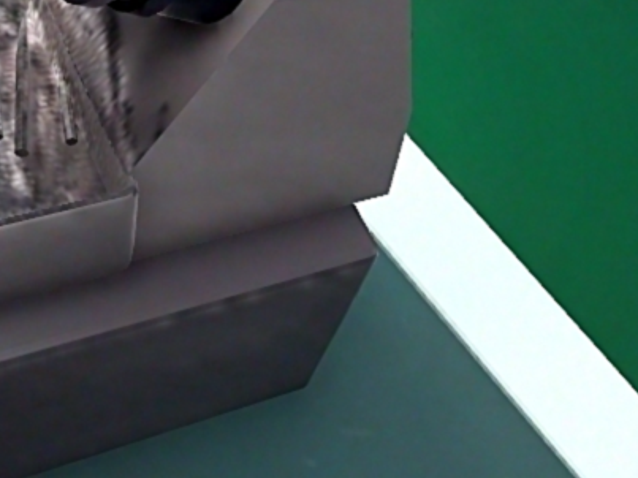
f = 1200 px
Q: What distance is point (520, 301) from the camera at?
A: 389 mm
Q: What is the distance between the camera and the soldering iron stand at (287, 19)?
A: 250 mm
Q: camera distance: point (553, 108) less than the soldering station at (110, 369)?
A: nope
Q: Estimate depth: point (493, 83).
A: 450 mm
Q: For this image, is the camera closer to point (426, 193) or not, when compared with point (225, 347)?
A: nope
Q: How far apart, point to point, are the soldering iron stand at (287, 19) and the soldering station at (110, 369)?
A: 92 mm
Q: Give the 3D distance separating point (426, 193) and point (520, 301).
A: 48 mm
